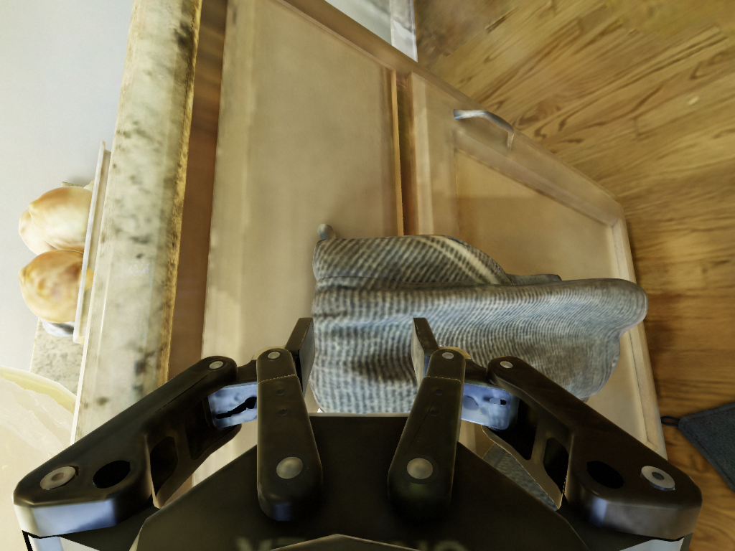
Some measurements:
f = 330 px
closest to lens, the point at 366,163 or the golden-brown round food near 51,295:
The point at 366,163.
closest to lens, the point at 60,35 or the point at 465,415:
The point at 465,415.
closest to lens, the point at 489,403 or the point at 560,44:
The point at 489,403.
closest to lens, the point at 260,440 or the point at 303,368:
The point at 260,440.
